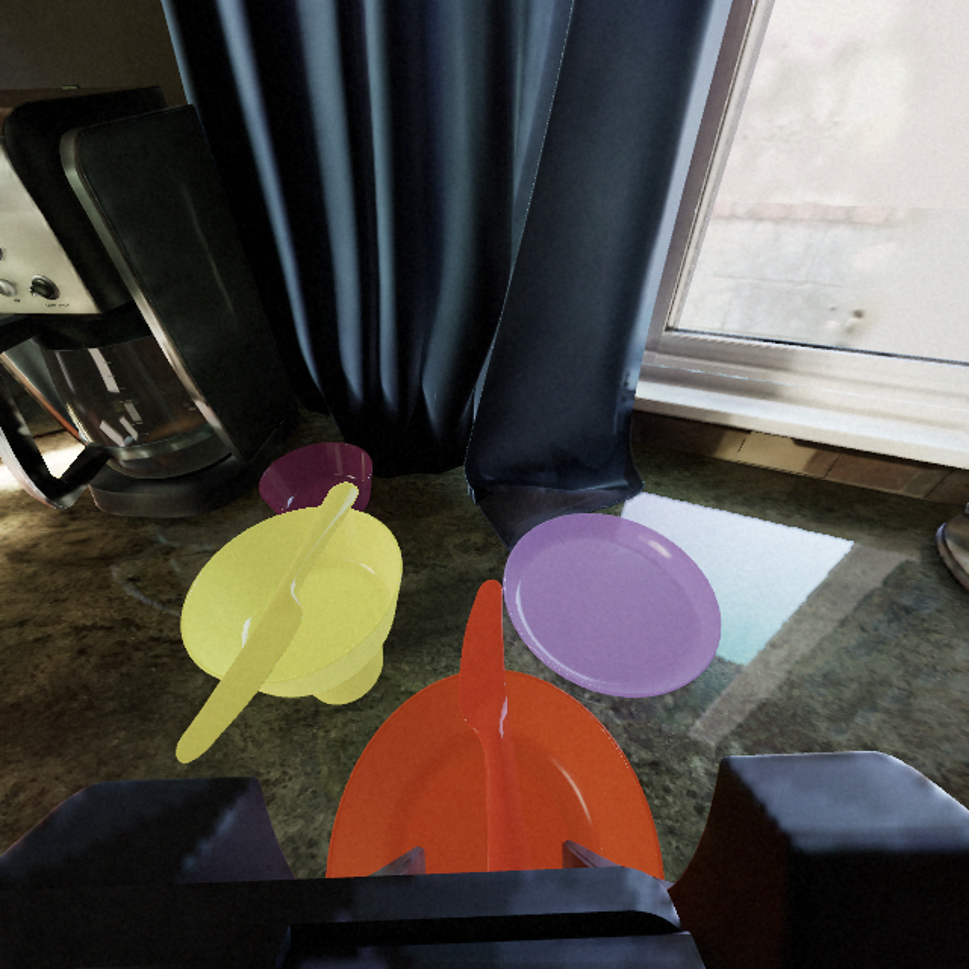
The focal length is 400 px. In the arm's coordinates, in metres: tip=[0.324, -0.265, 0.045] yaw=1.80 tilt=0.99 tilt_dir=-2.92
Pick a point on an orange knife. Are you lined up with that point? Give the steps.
Orange knife: at (482, 716)
Spot straight below the gripper: (493, 868)
Gap right in the picture ≈ -0.003 m
Gap up in the picture ≈ 0.048 m
Picture right, in the arm's axes = (cos(yaw), sin(yaw)) = (cos(1.80), sin(1.80)) = (-0.227, 0.974)
Picture up, in the arm's axes = (-sin(yaw), cos(yaw)) = (-0.974, -0.227)
Move = gap right × picture right + gap up × picture up = -0.003 × (-0.227, 0.974) + 0.048 × (-0.974, -0.227) = (-0.046, -0.014) m
New position = tip + move = (0.324, -0.265) + (-0.046, -0.014) = (0.278, -0.279) m
Distance to move = √((-0.046)² + (-0.014)²) = 0.048 m
Lined up (within 0.02 m)? 0.048 ≥ 0.02, so no
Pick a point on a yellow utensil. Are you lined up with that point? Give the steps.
Yellow utensil: at (211, 718)
Spot straight below the gripper: (493, 868)
Gap right in the picture ≈ -0.122 m
Gap up in the picture ≈ 0.051 m
Picture right, in the arm's axes = (cos(yaw), sin(yaw)) = (cos(1.80), sin(1.80)) = (-0.227, 0.974)
Picture up, in the arm's axes = (-sin(yaw), cos(yaw)) = (-0.974, -0.227)
Move = gap right × picture right + gap up × picture up = -0.122 × (-0.227, 0.974) + 0.051 × (-0.974, -0.227) = (-0.022, -0.130) m
New position = tip + move = (0.324, -0.265) + (-0.022, -0.130) = (0.302, -0.395) m
Distance to move = √((-0.022)² + (-0.130)²) = 0.132 m
Lined up (within 0.02 m)? 0.132 ≥ 0.02, so no
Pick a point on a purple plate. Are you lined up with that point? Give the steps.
Purple plate: at (650, 597)
Spot straight below the gripper: (493, 868)
Gap right in the picture ≈ 0.154 m
Gap up in the picture ≈ 0.193 m
Picture right, in the arm's axes = (cos(yaw), sin(yaw)) = (cos(1.80), sin(1.80)) = (-0.227, 0.974)
Picture up, in the arm's axes = (-sin(yaw), cos(yaw)) = (-0.974, -0.227)
Move = gap right × picture right + gap up × picture up = 0.154 × (-0.227, 0.974) + 0.193 × (-0.974, -0.227) = (-0.223, 0.106) m
New position = tip + move = (0.324, -0.265) + (-0.223, 0.106) = (0.101, -0.159) m
Distance to move = √((-0.223)² + 0.106²) = 0.247 m
Lined up (within 0.02 m)? 0.247 ≥ 0.02, so no
